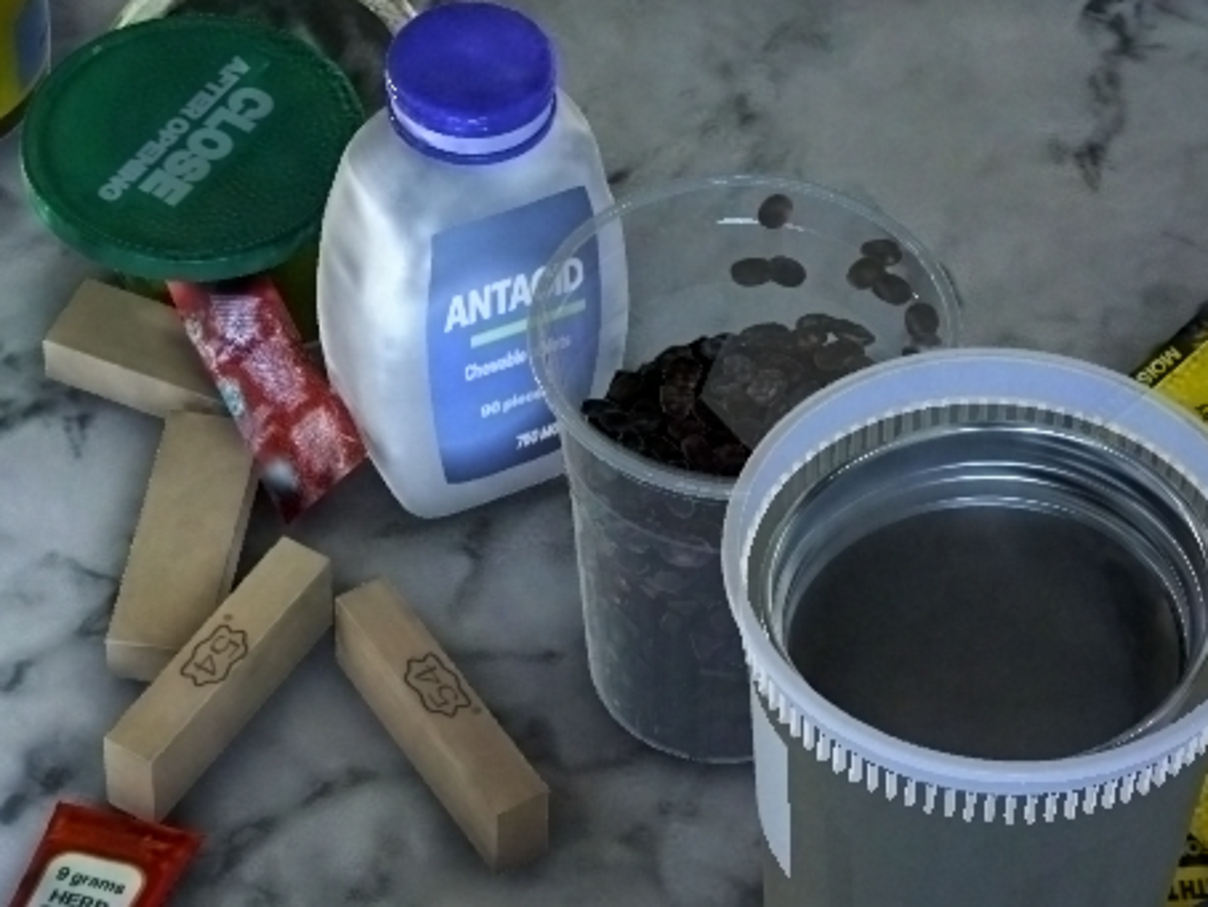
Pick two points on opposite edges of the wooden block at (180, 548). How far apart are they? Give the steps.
True size: about 2.6 cm
Opposite edges: (135, 536), (236, 564)
Size in the image = sqrt((236 - 135)^2 + (564 - 536)^2) = 105 px
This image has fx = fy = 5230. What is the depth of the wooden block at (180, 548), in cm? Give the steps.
Depth = focal length * true size / size in the image = 5230 * 2.6 / 105 = 129.5 cm
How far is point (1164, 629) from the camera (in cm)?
112.4
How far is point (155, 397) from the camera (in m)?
1.32
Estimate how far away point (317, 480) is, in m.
1.29
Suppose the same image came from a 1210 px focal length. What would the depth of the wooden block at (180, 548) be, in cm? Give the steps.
Depth = focal length * true size / size in the image = 1210 * 2.6 / 105 = 30.0 cm
